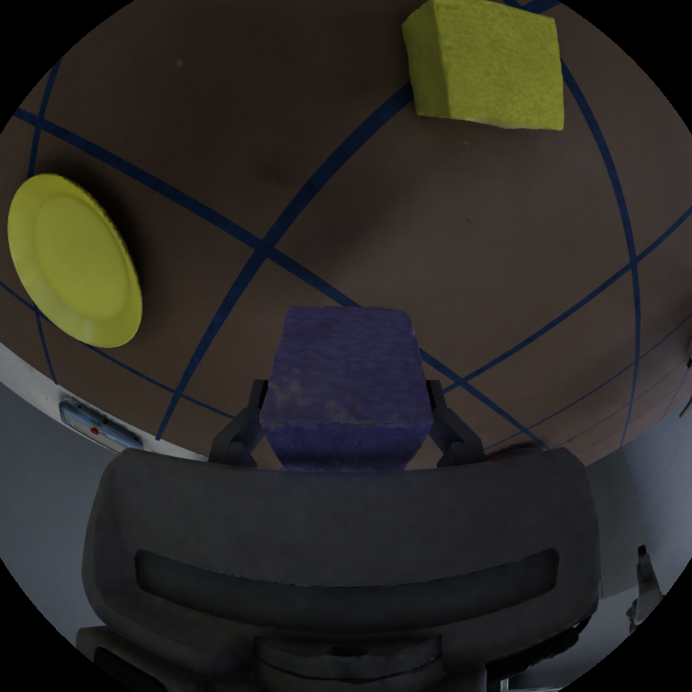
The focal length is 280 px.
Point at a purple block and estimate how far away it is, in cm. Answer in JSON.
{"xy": [364, 361], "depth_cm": 10.2}
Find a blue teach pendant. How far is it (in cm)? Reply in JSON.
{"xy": [78, 413], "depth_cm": 48.2}
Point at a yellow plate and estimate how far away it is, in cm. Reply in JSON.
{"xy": [66, 275], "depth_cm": 16.6}
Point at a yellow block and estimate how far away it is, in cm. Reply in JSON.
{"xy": [463, 82], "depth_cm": 6.1}
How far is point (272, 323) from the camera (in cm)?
22.8
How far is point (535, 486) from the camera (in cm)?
7.6
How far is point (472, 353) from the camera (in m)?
0.259
